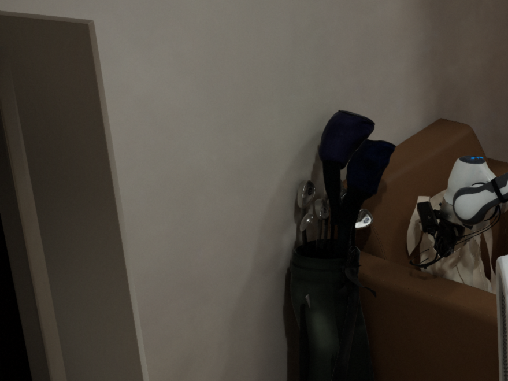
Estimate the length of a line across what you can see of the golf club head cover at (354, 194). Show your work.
True size ≈ 28.6 cm
Edges: (336, 240), (378, 140)
Size in pixels = √((378 - 336)² + (240 - 140)²) = 108 px
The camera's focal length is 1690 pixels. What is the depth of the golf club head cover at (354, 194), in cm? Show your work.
Distance from the camera = focal length · true size / size in pixels = 1690 · 28.6 / 108 = 447.5 cm
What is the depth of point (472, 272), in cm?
456.1
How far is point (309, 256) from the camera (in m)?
4.529
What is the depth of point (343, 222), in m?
4.450
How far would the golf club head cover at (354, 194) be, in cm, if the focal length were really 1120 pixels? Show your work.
Distance from the camera = focal length · true size / size in pixels = 1120 · 28.6 / 108 = 296.6 cm
